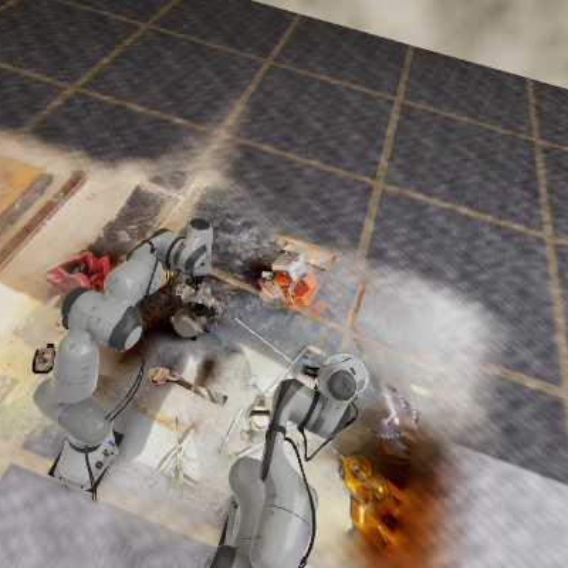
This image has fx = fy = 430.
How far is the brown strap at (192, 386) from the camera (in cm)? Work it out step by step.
Actual size ≈ 32.5 cm
Edges: (147, 372), (227, 397)
Size in the image = sqrt((227 - 147)^2 + (397 - 372)^2) = 84 px
Distance = focal length * actual size / size in the image = 430 * 32.5 / 84 = 166.4 cm
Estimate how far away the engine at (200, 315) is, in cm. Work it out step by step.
Actual size ≈ 21.9 cm
Edges: (170, 321), (224, 311)
Size in the image = sqrt((224 - 170)^2 + (321 - 311)^2) = 55 px
Distance = focal length * actual size / size in the image = 430 * 21.9 / 55 = 171.2 cm
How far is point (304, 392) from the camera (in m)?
1.035
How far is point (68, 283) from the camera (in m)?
1.790
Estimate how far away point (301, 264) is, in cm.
177.6
